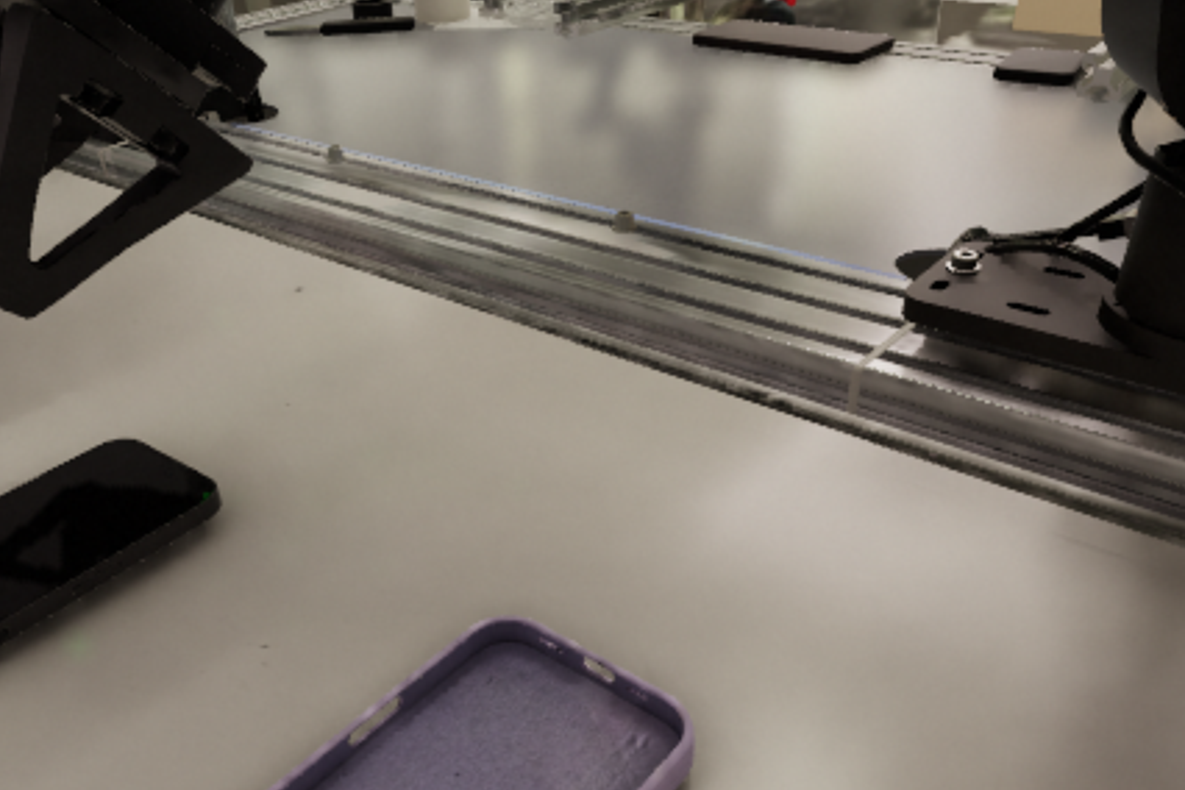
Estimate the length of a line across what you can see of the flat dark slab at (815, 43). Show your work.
Physical size ≈ 17.4 cm
Endpoints: (695, 31), (887, 51)
Apparent size = √((887 - 695)² + (51 - 31)²) = 193 px
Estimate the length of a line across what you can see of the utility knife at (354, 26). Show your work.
Physical size ≈ 15.6 cm
Endpoints: (264, 32), (414, 23)
Apparent size = √((414 - 264)² + (32 - 23)²) = 150 px
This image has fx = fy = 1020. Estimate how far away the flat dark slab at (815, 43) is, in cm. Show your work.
Distance = focal length × physical size / apparent size = 1020 × 17.4 / 193 = 92.0 cm
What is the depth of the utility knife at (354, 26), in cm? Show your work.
Distance = focal length × physical size / apparent size = 1020 × 15.6 / 150 = 106.1 cm
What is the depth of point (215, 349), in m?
0.491
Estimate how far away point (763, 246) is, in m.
0.525
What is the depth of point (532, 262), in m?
0.523
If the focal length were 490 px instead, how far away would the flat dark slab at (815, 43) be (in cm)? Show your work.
Distance = focal length × physical size / apparent size = 490 × 17.4 / 193 = 44.2 cm
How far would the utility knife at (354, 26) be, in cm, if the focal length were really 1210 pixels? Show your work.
Distance = focal length × physical size / apparent size = 1210 × 15.6 / 150 = 125.8 cm
